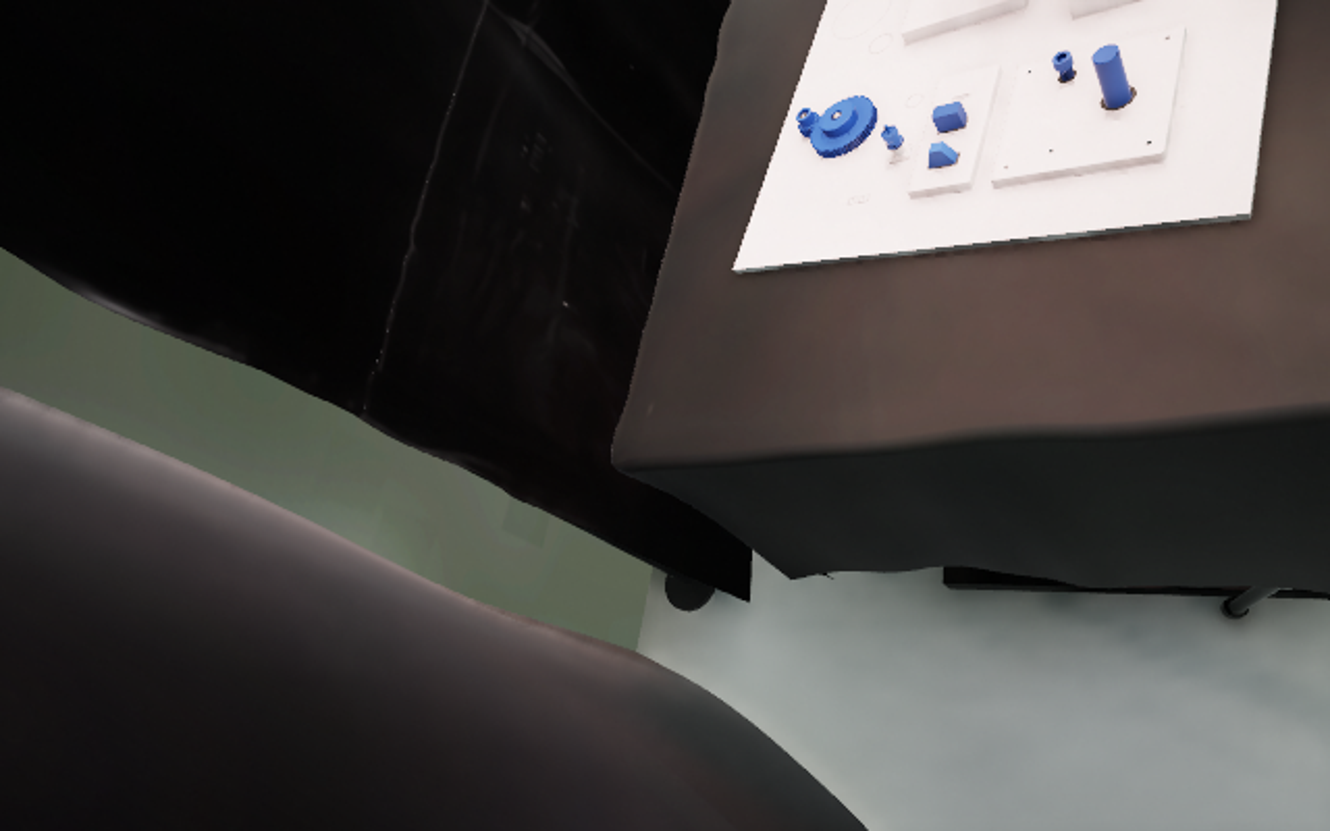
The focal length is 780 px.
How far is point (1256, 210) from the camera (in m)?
0.46
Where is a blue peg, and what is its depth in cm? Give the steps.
Location: (1114, 75)
Edges: (1102, 45), (1121, 105)
Apparent span = √((1121 − 1102)² + (105 − 45)²) = 63 px
True span ≈ 4.4 cm
Distance = focal length × true span / apparent span = 780 × 4.4 / 63 = 54.5 cm
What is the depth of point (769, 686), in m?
1.34
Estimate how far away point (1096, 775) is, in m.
1.01
